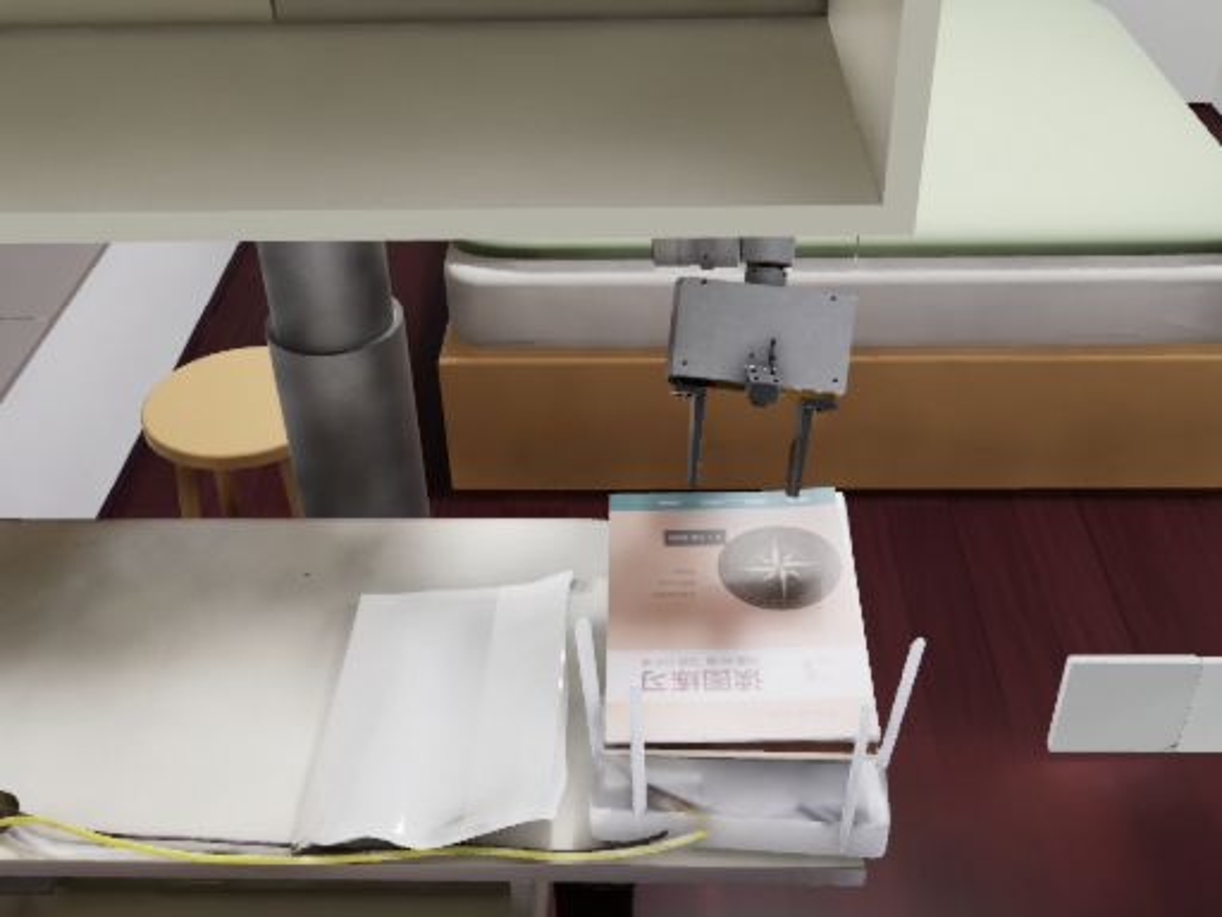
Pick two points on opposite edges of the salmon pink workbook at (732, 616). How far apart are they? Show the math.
Actual span ≈ 20.7 cm
Edge pixels: (609, 620), (856, 613)
Span in pixels = sqrt((856 - 609)^2 + (620 - 613)^2) = 247 px
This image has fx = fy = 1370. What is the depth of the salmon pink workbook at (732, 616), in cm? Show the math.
Depth = focal length * actual span / span in pixels = 1370 * 20.7 / 247 = 114.8 cm
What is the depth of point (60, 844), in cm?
110.1
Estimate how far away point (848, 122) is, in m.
0.795
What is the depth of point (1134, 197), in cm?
239.7
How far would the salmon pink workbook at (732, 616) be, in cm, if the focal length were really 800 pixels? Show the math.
Depth = focal length * actual span / span in pixels = 800 * 20.7 / 247 = 67.0 cm
